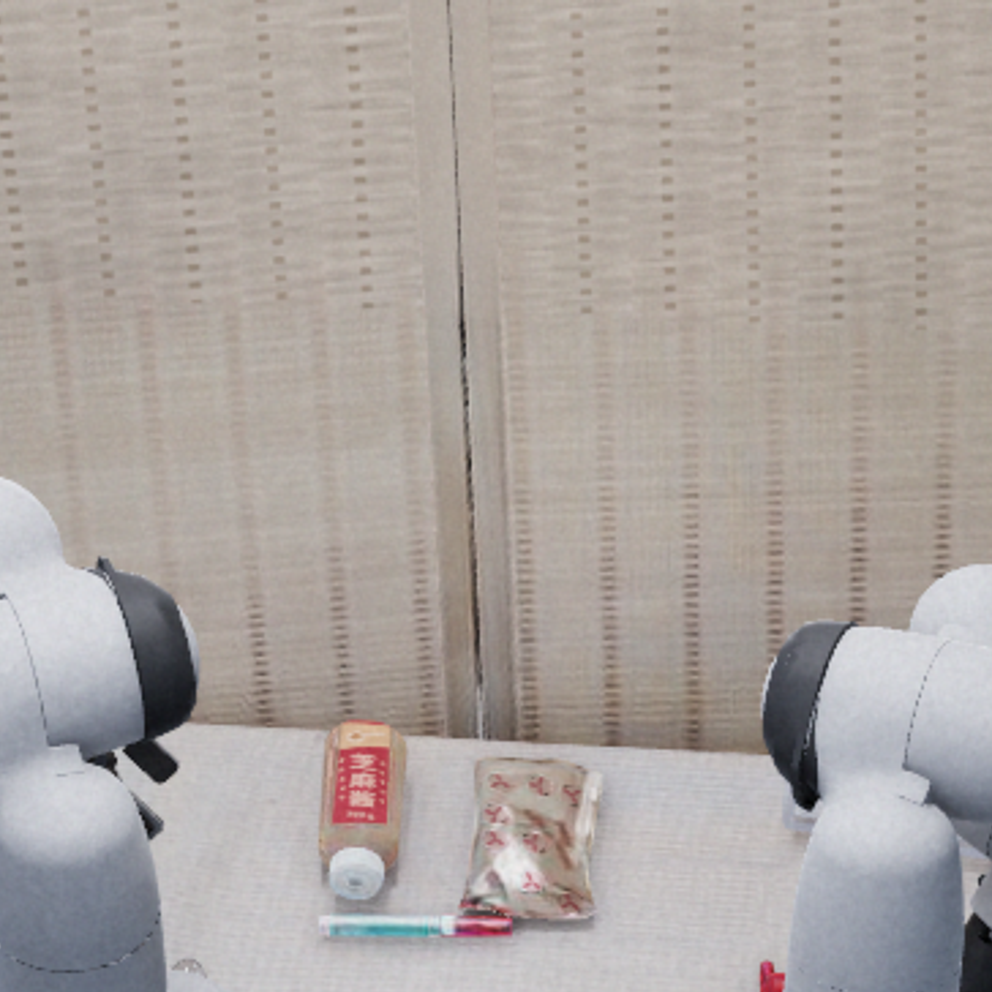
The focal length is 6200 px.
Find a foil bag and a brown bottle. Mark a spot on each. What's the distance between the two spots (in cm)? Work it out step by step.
Foil bag: at (521, 851), depth ≈ 468.9 cm
Brown bottle: at (361, 756), depth ≈ 472.4 cm
Offset across the image ≈ 14.4 cm
Depth offset = 472.4 − 468.9 = 3.5 cm
Distance = √(offset across the image² + depth offset²) = √(14.4² + 3.5²) = 14.8 cm
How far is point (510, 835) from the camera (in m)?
4.699
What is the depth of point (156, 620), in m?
3.864
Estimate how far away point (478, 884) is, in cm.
468.5
